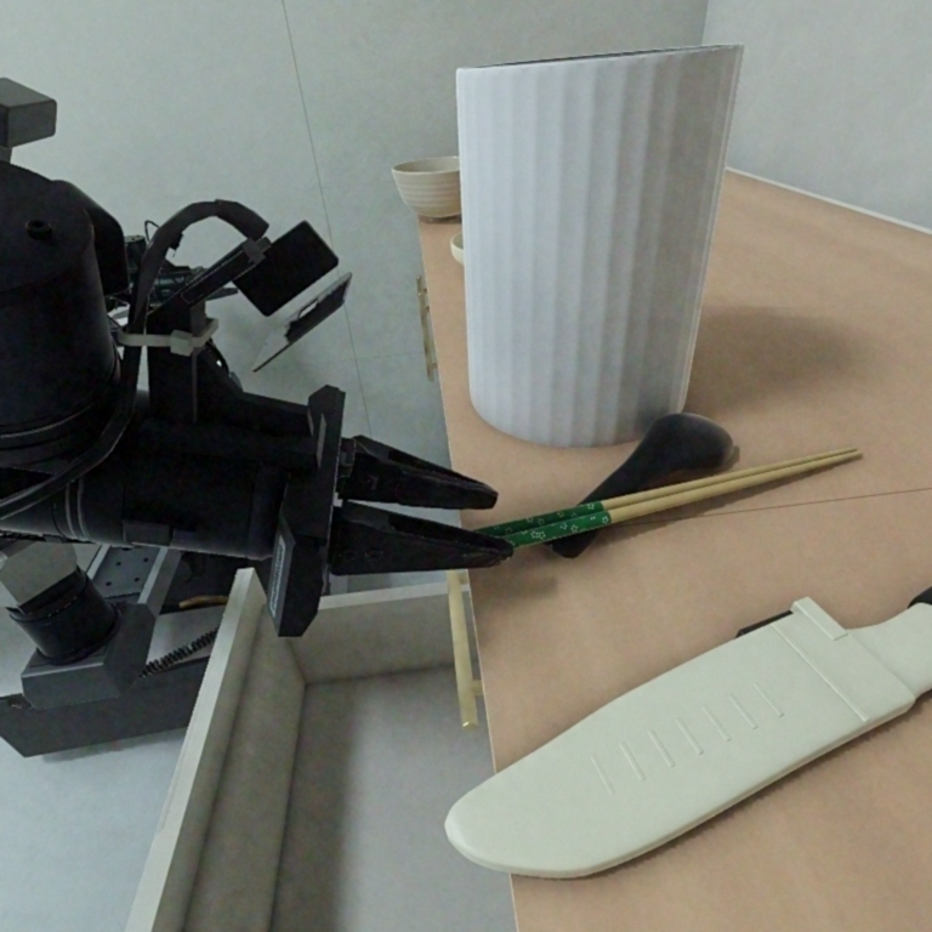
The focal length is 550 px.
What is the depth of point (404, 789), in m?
0.585
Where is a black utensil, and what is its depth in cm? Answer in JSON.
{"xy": [706, 437], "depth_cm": 30.4}
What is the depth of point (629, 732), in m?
0.186
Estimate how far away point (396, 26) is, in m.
1.009
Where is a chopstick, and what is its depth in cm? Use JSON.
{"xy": [595, 509], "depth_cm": 26.8}
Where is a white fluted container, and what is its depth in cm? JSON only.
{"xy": [601, 183], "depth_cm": 25.4}
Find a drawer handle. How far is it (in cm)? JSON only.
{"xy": [460, 646], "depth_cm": 37.7}
